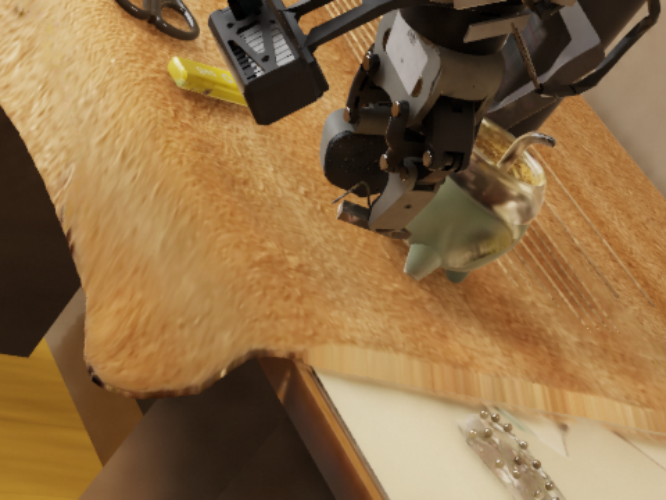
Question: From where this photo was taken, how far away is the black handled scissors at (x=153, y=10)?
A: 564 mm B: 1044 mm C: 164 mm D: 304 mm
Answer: B

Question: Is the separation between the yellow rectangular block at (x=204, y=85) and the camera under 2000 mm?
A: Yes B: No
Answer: A

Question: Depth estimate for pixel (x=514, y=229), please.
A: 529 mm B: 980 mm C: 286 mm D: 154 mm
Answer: B

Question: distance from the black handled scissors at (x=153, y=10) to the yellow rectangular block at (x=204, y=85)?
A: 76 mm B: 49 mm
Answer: A

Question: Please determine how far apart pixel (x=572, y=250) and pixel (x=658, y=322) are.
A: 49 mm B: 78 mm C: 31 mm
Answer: B

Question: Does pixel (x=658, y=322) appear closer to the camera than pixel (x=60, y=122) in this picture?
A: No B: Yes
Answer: A

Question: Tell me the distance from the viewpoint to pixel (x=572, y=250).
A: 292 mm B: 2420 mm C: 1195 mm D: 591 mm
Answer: C

